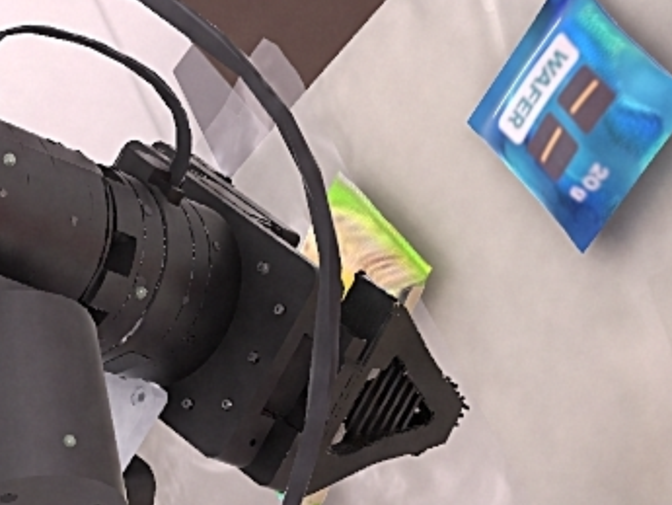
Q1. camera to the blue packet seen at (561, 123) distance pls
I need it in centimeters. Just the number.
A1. 124.7

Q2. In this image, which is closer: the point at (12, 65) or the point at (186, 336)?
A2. point at (186, 336)

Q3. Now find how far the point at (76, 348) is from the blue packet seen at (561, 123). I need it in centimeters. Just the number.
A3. 30.5

